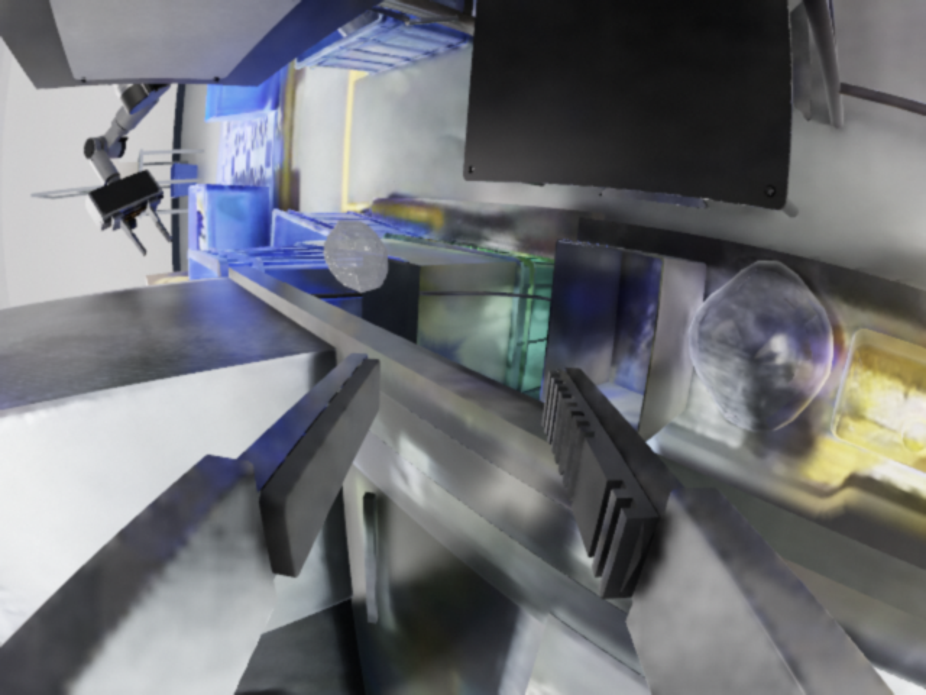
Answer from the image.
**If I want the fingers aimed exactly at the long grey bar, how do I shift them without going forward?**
left by 56 millimeters / down by 153 millimeters

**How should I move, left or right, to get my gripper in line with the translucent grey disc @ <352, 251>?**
left

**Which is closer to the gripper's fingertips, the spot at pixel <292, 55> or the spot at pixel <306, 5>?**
the spot at pixel <306, 5>

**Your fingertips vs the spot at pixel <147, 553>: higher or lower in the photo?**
higher

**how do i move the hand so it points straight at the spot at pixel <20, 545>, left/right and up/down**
left by 217 millimeters / down by 94 millimeters

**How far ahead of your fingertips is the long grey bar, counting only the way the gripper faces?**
110 millimeters

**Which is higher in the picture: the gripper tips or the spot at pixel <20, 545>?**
the gripper tips

